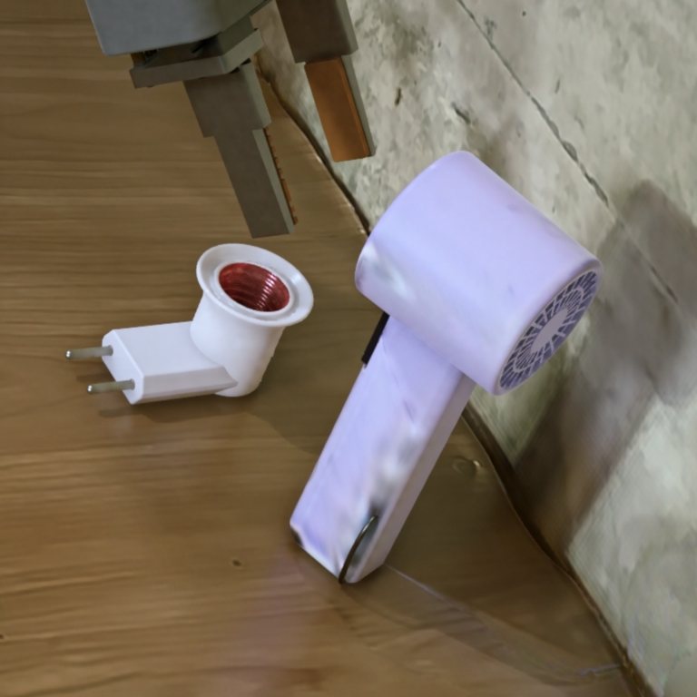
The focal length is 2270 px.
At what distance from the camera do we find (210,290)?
32.40 inches

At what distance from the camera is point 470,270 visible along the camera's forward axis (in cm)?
70.3

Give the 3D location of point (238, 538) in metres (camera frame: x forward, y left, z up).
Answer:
(0.795, 0.039, -0.067)

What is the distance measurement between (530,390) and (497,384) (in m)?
0.152

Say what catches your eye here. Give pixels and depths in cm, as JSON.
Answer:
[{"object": "lilac handheld fan", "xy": [448, 297], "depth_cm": 70.7}, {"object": "white plug adapter socket", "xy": [252, 323], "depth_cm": 82.0}]

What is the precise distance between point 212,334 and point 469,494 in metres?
0.116

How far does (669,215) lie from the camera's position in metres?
0.794

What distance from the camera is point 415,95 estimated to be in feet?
3.054

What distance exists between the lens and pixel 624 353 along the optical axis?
81.6 cm

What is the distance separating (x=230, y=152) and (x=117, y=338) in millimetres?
102

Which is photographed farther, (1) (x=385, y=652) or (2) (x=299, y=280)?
(2) (x=299, y=280)

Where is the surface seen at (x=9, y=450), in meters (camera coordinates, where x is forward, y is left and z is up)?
(0.788, 0.118, -0.035)

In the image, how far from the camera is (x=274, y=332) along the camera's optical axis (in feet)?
2.736

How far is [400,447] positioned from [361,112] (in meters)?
0.136

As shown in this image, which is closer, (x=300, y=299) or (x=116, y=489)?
(x=116, y=489)

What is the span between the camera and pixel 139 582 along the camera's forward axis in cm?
76.2

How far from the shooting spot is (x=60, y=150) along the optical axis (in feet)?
3.062

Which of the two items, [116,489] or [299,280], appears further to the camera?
[299,280]
